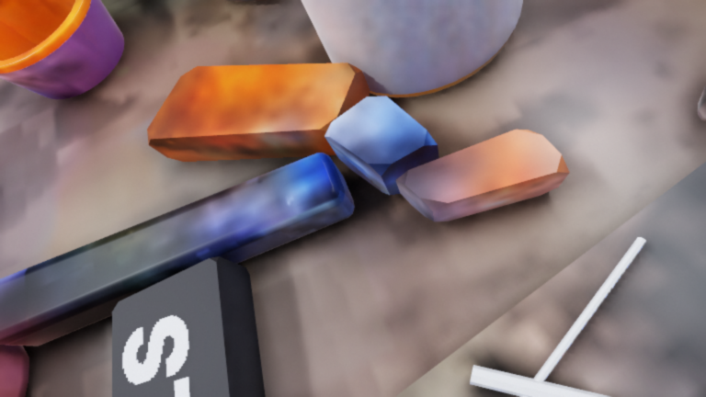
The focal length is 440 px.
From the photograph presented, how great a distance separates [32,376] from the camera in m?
0.145

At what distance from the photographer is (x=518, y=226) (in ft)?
0.407

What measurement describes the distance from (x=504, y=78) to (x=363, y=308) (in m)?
0.084

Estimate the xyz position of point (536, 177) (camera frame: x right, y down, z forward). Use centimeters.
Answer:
(4.4, -0.5, 10.7)

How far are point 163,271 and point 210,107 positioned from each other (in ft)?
0.173

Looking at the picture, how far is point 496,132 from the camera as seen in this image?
0.443ft

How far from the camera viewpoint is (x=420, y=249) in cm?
12.9

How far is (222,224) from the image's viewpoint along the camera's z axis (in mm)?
126

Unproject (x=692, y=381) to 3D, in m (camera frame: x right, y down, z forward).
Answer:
(0.073, 0.039, 0.094)

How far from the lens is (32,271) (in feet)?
0.448

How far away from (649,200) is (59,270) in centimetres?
17.1

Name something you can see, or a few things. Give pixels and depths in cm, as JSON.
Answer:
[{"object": "orange faceted block", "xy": [270, 101], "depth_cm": 13.6}, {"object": "peach-orange faceted block", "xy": [506, 164], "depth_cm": 11.0}, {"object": "purple cup", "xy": [73, 66], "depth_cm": 17.0}, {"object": "small blue faceted block", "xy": [371, 153], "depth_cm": 11.5}]

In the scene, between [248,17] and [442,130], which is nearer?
[442,130]

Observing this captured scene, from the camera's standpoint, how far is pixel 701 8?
133 mm

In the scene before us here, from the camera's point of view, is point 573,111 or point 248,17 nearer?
point 573,111

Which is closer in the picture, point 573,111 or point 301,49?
point 573,111

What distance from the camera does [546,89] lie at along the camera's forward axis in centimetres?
13.6

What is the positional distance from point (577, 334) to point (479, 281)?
1.12 inches
